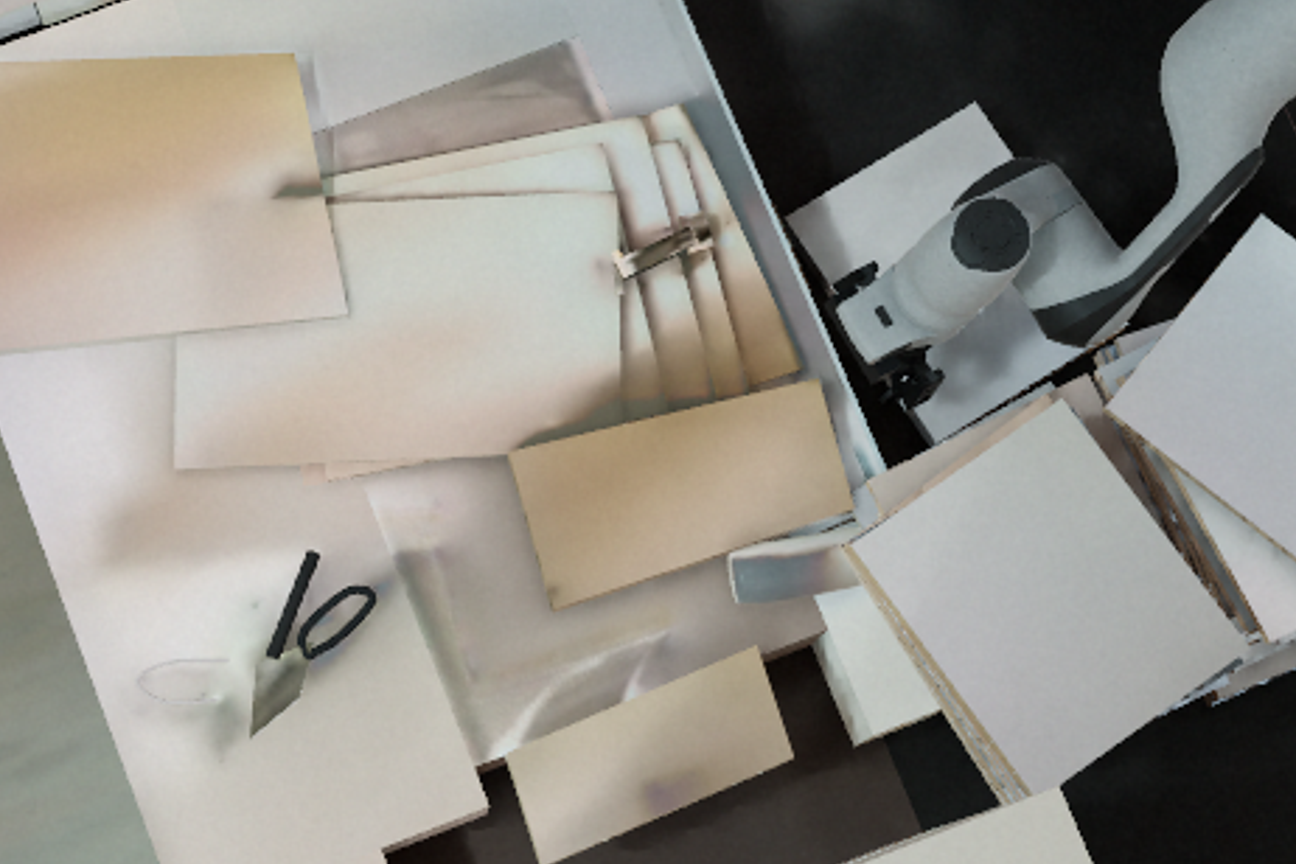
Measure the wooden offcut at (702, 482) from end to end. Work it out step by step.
Actual span ≈ 30.9 cm
Edge pixels: (530, 532), (835, 445)
Span in pixels = √((835 − 530)² + (532 − 445)²) = 317 px
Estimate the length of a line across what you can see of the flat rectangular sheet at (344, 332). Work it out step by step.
Actual span ≈ 43.5 cm
Edge pixels: (177, 340), (619, 320)
Span in pixels = √((619 − 177)² + (340 − 320)²) = 442 px
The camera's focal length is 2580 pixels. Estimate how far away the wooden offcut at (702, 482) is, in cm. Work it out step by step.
Distance = focal length × actual span / span in pixels = 2580 × 30.9 / 317 = 251.5 cm
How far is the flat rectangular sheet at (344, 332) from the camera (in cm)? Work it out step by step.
Distance = focal length × actual span / span in pixels = 2580 × 43.5 / 442 = 253.9 cm
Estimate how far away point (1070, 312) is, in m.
2.35
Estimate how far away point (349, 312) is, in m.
2.54
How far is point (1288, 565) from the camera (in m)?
2.34
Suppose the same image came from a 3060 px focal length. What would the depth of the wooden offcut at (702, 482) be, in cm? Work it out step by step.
Distance = focal length × actual span / span in pixels = 3060 × 30.9 / 317 = 298.3 cm
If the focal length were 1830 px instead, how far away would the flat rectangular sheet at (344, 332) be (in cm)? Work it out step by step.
Distance = focal length × actual span / span in pixels = 1830 × 43.5 / 442 = 180.1 cm
